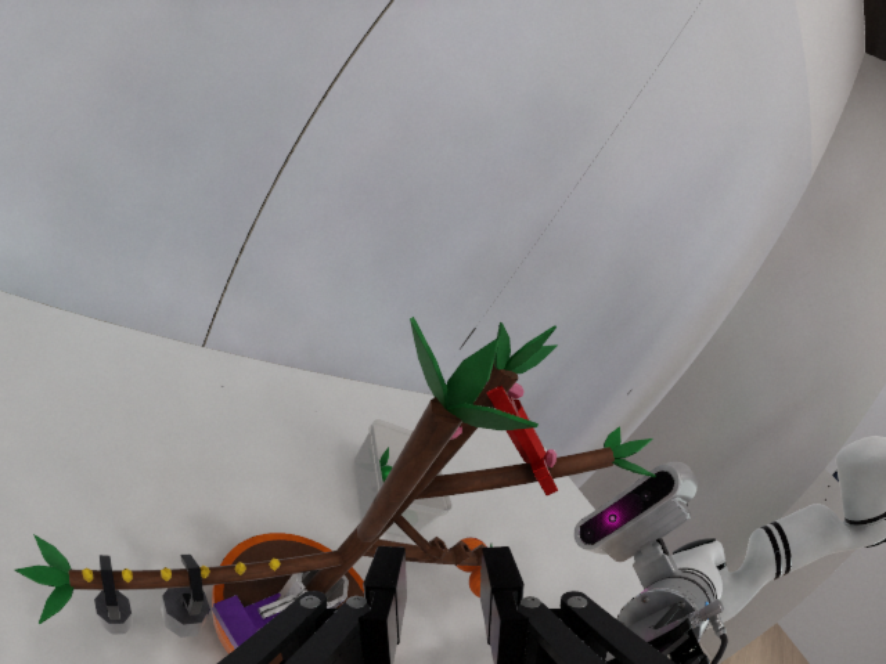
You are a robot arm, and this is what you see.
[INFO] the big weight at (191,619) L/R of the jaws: left
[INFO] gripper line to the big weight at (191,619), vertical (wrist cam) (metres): 0.091 down
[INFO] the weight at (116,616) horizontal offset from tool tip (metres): 0.156 left
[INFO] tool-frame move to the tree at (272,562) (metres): 0.090 left, 0.052 down, 0.084 forward
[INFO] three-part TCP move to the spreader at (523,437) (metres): 0.038 right, 0.020 up, 0.088 forward
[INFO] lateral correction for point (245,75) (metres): 0.193 left
